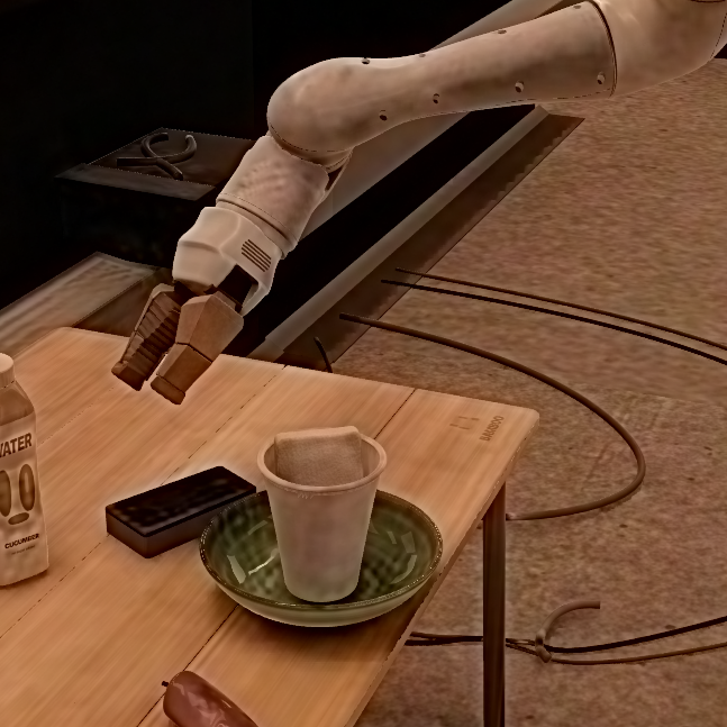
From where the camera is, is pixel (688, 14) the more distant one compared to pixel (434, 452)? True or false? False
need distance pixel (210, 305) to the white bottle at (7, 479)
[m] Leave out the unit. 0.22
What is the Euclidean distance between the black rectangular block at (132, 519) and the white plastic cup at (328, 523) (m)? Leave out the unit. 0.22
Estimate the camera's range to the black rectangular block at (132, 519). [m] Leave out the unit. 1.34
How far away does the white bottle at (7, 479) sit from the point where this was shot (m)? Leave out the unit. 1.25
How far from the camera would you say pixel (198, 229) is (m)? Leave out the unit. 1.33
What depth does the camera see the white plastic cup at (328, 523) at (m)? Leave out the unit. 1.21
